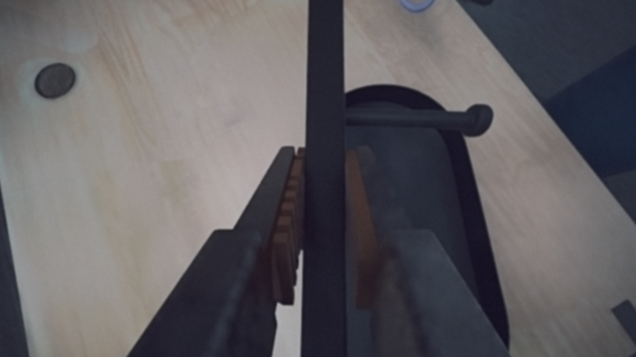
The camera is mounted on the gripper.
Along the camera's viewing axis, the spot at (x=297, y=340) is 0.232m out.
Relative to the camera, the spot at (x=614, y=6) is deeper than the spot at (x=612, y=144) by 0.746m.
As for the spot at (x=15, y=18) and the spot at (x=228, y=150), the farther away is the spot at (x=15, y=18).
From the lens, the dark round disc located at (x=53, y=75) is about 0.314m away.
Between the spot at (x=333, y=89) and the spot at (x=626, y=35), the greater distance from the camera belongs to the spot at (x=626, y=35).
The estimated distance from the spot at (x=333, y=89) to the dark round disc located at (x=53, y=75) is 0.429m.
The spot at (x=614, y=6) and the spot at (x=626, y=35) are 0.158m apart.
